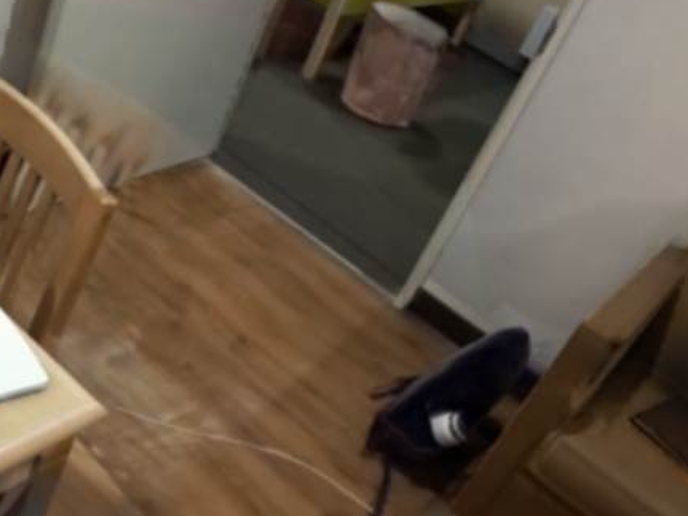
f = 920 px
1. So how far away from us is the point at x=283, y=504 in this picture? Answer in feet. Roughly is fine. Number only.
7
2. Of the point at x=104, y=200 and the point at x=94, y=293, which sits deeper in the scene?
point at x=94, y=293
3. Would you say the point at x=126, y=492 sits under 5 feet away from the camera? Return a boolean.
False
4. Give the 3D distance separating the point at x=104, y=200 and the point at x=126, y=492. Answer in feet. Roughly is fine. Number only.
3
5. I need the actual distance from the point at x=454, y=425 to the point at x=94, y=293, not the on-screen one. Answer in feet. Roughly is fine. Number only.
3
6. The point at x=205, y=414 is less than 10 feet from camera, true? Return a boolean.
True
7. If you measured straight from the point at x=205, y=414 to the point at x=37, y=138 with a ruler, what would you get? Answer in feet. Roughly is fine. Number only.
4
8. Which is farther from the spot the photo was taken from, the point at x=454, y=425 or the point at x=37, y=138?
point at x=454, y=425
